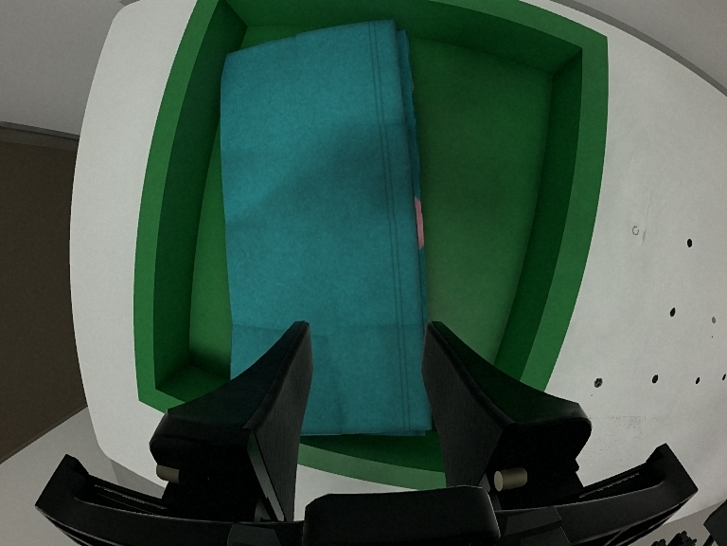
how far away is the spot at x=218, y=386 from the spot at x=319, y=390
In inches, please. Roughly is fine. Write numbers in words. Four inches
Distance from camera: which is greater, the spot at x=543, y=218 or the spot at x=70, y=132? The spot at x=70, y=132
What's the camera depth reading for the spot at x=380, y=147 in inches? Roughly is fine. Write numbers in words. Eight inches
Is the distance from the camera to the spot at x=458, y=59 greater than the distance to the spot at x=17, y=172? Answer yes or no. No
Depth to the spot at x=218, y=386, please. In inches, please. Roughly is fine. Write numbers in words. Ten inches
